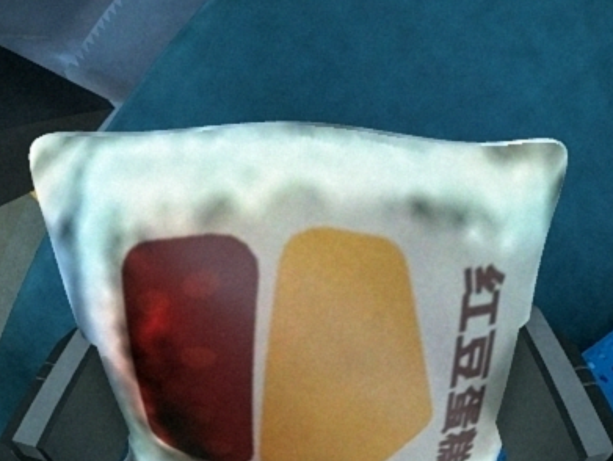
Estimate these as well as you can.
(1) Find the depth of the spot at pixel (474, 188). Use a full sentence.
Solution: The range from the camera to the spot at pixel (474, 188) is 5.7 centimetres.
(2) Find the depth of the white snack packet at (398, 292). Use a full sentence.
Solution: The range from the camera to the white snack packet at (398, 292) is 5.8 centimetres.
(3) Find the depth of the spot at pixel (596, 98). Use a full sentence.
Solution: The range from the camera to the spot at pixel (596, 98) is 14.1 centimetres.
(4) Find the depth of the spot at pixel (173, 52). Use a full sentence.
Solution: The range from the camera to the spot at pixel (173, 52) is 14.8 centimetres.
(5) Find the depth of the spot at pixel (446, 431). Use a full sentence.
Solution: The range from the camera to the spot at pixel (446, 431) is 6.8 centimetres.
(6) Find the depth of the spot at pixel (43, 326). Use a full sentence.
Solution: The range from the camera to the spot at pixel (43, 326) is 19.7 centimetres.
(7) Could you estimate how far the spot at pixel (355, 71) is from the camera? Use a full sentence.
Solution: The camera is separated from the spot at pixel (355, 71) by 14.7 centimetres.
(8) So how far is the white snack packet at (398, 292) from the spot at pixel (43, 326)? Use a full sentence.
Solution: As the crow flies, the white snack packet at (398, 292) to the spot at pixel (43, 326) is 22.0 centimetres.
